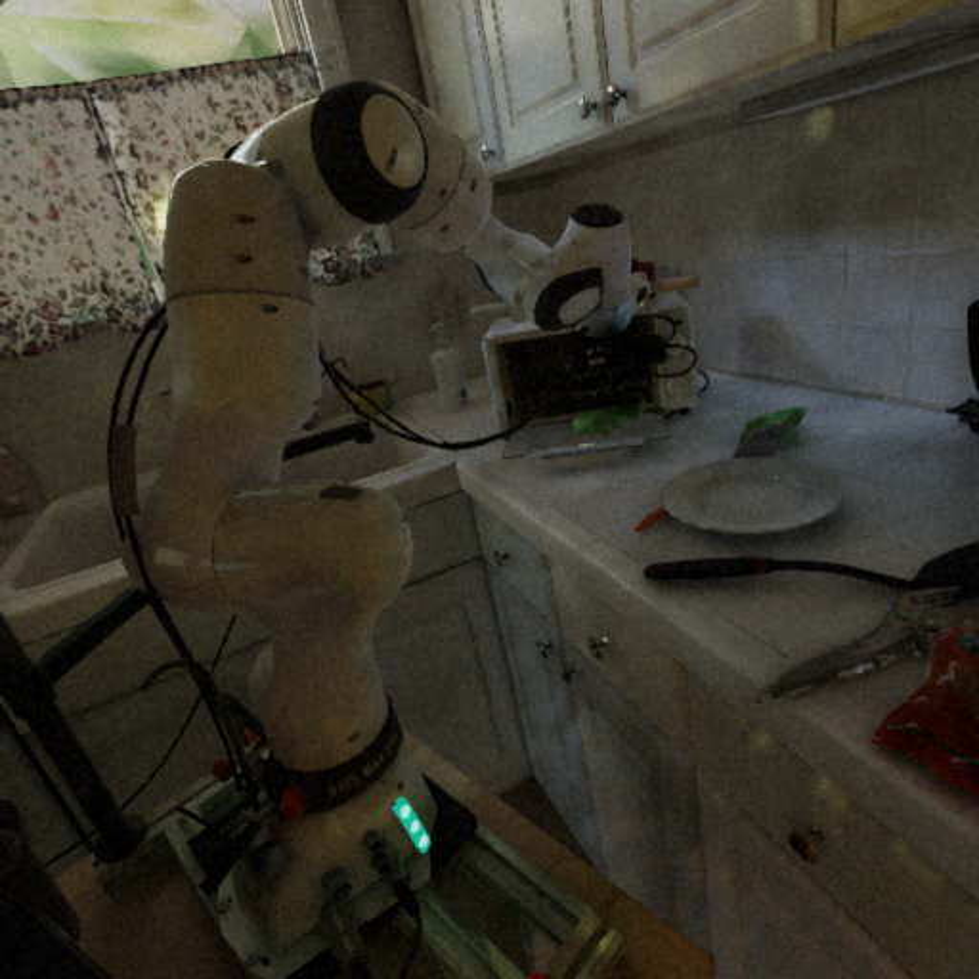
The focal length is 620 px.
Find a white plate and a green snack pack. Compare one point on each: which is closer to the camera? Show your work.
White plate: at (773, 492), depth ~ 79.2 cm
Green snack pack: at (624, 412), depth ~ 102.8 cm
Comparison: 79.2 < 102.8
Answer: white plate
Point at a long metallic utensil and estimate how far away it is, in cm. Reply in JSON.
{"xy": [913, 643], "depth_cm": 51.9}
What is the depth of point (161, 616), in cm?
49.9
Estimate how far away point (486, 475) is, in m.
1.06
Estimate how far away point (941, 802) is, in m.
0.39
